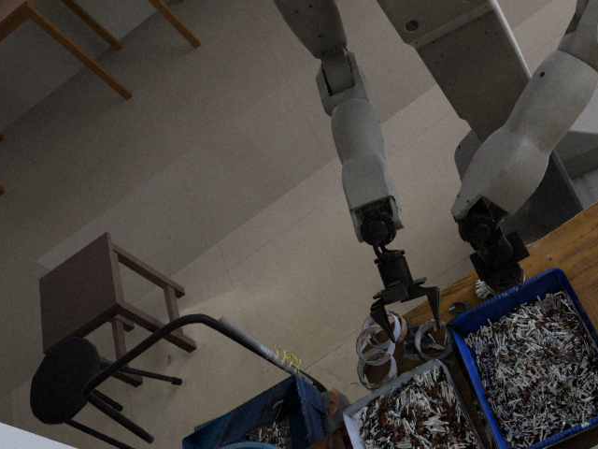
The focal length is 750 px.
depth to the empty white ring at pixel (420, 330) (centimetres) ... 162
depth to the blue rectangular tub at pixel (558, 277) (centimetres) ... 148
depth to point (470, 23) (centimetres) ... 153
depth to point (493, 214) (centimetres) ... 130
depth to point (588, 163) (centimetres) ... 220
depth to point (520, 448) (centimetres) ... 140
